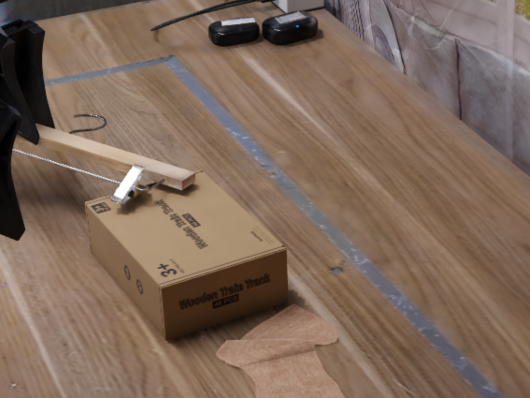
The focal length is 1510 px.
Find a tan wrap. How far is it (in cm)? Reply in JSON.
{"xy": [288, 351], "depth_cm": 149.0}
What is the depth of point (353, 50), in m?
2.116
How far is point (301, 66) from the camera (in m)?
2.079
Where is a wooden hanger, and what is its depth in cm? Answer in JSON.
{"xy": [135, 172], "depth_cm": 162.9}
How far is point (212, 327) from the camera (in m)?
1.542
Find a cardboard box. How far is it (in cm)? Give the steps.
Position in the image: (187, 287)
Edge pixels: (110, 276), (265, 228)
Apparent span = √((265 - 110)² + (276 - 228)²) = 162 px
Real span ≈ 17.7 cm
Distance from the camera = focal length · real span / apparent span = 1510 · 17.7 / 162 = 165.0 cm
